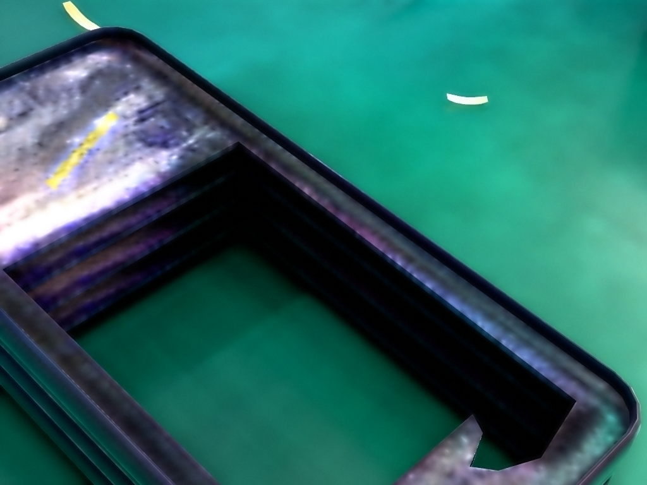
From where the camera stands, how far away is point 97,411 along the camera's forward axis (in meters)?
0.182

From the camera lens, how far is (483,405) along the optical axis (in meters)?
0.229

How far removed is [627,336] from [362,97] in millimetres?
112

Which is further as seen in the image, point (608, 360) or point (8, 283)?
point (608, 360)

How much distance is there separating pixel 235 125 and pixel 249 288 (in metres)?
0.042

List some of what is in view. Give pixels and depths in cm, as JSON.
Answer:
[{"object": "pale curved strip", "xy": [68, 8], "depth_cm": 33.5}]

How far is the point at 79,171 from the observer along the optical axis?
23.0cm

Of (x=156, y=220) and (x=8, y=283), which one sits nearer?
(x=8, y=283)

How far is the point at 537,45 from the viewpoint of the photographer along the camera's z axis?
1.137ft

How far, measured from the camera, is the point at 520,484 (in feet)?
0.595

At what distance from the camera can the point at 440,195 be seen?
11.36 inches

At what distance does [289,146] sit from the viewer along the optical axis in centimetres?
23.9

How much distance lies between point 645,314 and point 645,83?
0.104 metres

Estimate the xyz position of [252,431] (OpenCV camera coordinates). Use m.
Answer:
(-0.016, 0.042, 0.228)

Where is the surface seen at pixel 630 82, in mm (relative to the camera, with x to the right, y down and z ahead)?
(101, -53, 336)

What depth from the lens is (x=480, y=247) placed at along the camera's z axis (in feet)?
0.902

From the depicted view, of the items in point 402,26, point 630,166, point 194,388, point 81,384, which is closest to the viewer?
point 81,384

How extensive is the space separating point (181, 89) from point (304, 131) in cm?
5.8
